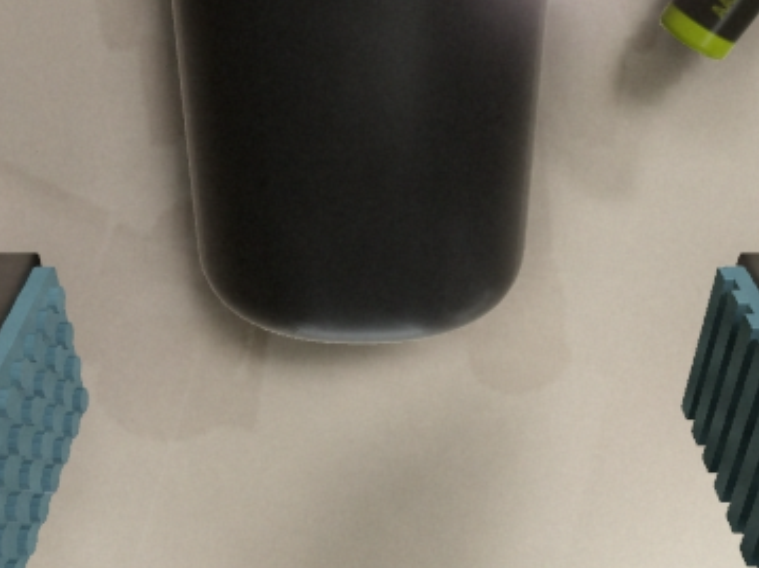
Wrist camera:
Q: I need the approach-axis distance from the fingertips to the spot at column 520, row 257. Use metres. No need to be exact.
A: Around 0.02 metres to go.
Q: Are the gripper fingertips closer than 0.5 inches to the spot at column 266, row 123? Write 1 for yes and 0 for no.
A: 0
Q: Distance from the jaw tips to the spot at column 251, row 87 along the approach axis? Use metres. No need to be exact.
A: Approximately 0.01 metres.
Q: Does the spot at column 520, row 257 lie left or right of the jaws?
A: Right, as far as I can tell.
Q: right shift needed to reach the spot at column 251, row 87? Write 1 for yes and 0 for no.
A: 0
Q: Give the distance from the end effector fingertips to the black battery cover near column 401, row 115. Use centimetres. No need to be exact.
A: It measures 2 centimetres.
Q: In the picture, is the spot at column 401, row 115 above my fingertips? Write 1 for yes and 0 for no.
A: 1.
